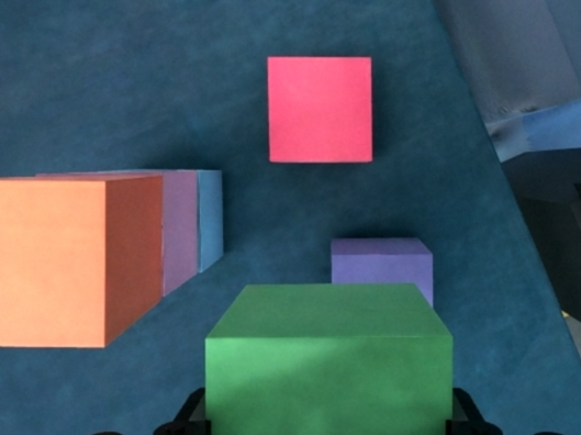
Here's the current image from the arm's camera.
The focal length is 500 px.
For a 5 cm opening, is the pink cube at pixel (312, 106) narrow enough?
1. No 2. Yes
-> 1.
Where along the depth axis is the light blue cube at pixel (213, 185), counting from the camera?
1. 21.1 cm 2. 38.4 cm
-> 2.
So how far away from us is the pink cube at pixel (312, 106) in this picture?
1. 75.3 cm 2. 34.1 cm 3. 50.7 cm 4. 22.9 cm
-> 2.
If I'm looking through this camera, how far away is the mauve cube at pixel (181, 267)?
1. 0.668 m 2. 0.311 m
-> 2.
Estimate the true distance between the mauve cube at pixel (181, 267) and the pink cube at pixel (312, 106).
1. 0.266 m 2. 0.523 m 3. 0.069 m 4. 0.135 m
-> 4.
